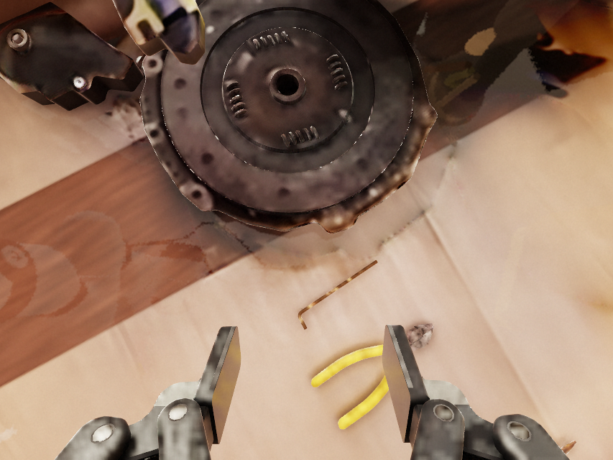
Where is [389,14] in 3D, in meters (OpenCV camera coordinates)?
(0.075, -0.194, 0.291)

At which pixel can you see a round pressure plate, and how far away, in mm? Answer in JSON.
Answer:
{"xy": [419, 121], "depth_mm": 281}

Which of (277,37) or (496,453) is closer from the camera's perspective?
(496,453)

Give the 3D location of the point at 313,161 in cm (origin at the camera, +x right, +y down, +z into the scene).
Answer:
(0.6, -5.9, 27.8)

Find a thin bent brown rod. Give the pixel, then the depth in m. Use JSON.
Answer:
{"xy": [350, 279], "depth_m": 0.304}

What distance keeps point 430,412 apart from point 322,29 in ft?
1.00

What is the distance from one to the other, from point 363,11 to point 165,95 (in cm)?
19.0

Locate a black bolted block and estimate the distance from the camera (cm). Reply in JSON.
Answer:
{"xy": [70, 56], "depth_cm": 29.7}

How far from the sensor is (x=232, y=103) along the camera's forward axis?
278mm

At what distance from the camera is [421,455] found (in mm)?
83

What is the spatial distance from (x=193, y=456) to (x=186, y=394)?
0.088ft

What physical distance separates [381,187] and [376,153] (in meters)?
0.03

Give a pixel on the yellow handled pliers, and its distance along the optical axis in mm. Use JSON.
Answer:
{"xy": [374, 353], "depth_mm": 291}

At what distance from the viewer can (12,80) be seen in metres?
0.30

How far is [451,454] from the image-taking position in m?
0.08

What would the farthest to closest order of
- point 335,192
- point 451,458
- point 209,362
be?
point 335,192 > point 209,362 > point 451,458

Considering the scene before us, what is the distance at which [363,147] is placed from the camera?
0.28 meters

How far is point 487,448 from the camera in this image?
89 mm

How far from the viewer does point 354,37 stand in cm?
28.7

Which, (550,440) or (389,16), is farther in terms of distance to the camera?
(389,16)

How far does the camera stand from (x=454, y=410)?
9.4 centimetres
